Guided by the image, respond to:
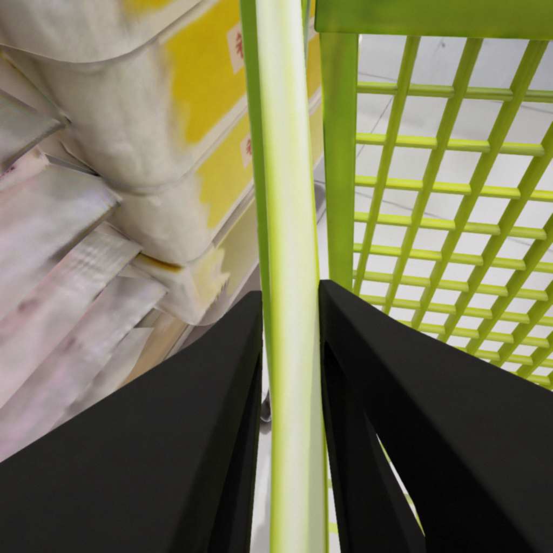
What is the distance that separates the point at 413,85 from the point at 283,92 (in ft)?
0.32

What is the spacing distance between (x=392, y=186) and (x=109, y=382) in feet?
1.62

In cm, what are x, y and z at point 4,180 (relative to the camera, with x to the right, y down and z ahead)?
(-23.8, -8.4, 33.0)

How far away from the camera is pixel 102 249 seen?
445mm

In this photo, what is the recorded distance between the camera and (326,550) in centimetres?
7.4

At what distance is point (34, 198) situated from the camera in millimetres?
350

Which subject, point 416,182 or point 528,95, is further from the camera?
point 416,182

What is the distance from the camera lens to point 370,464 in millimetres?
66

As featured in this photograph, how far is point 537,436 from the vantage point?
2.7cm

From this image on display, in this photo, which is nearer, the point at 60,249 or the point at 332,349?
the point at 332,349

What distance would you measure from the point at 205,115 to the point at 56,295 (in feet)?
0.82

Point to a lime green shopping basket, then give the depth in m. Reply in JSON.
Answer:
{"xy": [492, 18], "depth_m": 0.136}

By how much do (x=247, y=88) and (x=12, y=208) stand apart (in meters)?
0.30

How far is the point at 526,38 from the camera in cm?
13.9

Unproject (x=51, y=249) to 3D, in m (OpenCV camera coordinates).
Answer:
(-0.213, -0.025, 0.357)

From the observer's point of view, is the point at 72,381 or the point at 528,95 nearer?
the point at 528,95

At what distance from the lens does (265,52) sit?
9.6 cm

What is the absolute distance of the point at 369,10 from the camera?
0.460 ft
